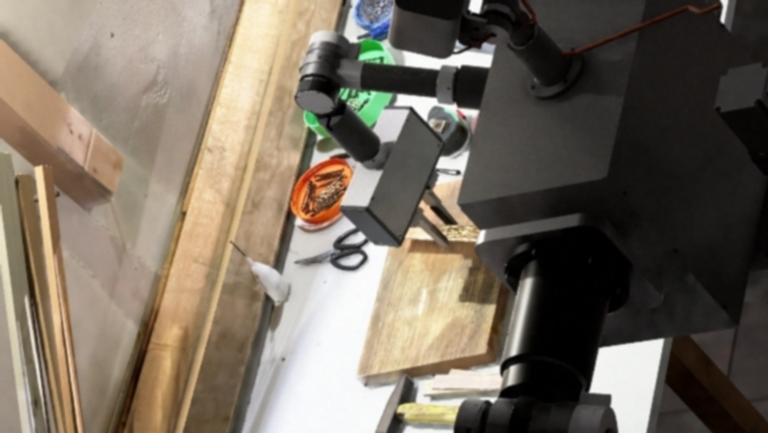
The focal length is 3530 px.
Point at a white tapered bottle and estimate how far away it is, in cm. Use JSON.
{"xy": [279, 286], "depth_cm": 460.9}
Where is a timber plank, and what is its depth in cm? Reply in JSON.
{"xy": [216, 227], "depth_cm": 467.1}
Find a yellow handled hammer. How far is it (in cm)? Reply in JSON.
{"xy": [404, 388], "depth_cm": 437.9}
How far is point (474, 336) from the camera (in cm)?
435.4
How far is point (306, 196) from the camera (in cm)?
470.7
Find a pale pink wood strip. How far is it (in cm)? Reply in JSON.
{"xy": [492, 382], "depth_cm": 430.1}
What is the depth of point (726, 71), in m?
3.745
